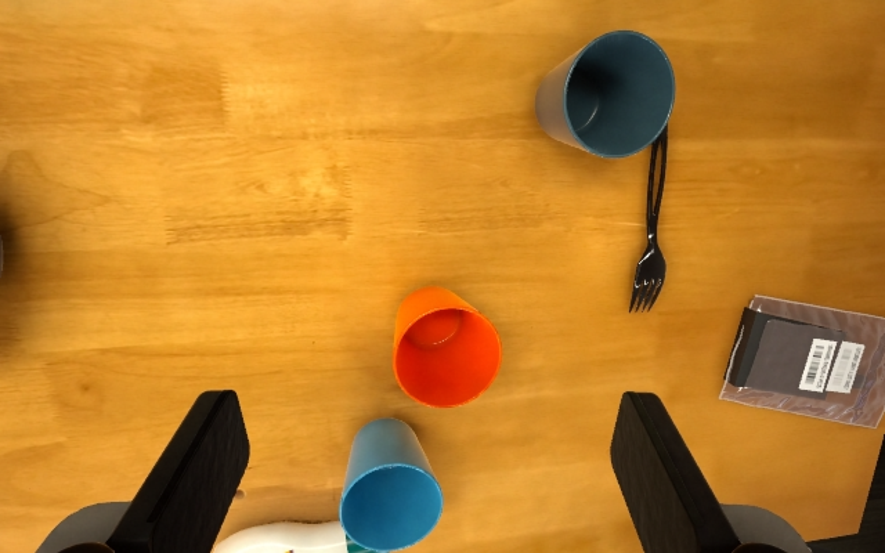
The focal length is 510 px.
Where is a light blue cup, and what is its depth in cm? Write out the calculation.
Pixel: (374, 508)
Opposite edges: (345, 476), (442, 496)
Apparent span = sqrt((442 - 345)^2 + (496 - 476)^2) = 99 px
Actual span: about 7.4 cm
Depth = focal length * actual span / apparent span = 510 * 7.4 / 99 = 38.1 cm
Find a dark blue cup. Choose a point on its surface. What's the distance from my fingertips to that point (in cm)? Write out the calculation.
Where the fingertips would meet: at (430, 384), depth: about 12.8 cm
Dark blue cup: at (638, 87), depth: about 35.6 cm
Ahead = object depth - fingertip depth = 35.6 - 12.8 = 22.8 cm
Right of the fingertips: about 14.0 cm
Down from the fingertips: about -16.0 cm
Straight-line distance = sqrt(ahead^2 + right^2 + down^2) = sqrt(22.8^2 + 14.0^2 + (-16.0)^2) = 31.2 cm
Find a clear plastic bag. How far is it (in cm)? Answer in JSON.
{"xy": [806, 353], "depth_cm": 48.8}
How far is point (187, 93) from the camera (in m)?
0.351
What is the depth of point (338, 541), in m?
0.435
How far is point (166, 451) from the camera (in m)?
0.095
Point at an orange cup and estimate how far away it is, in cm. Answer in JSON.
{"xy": [444, 339], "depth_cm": 43.2}
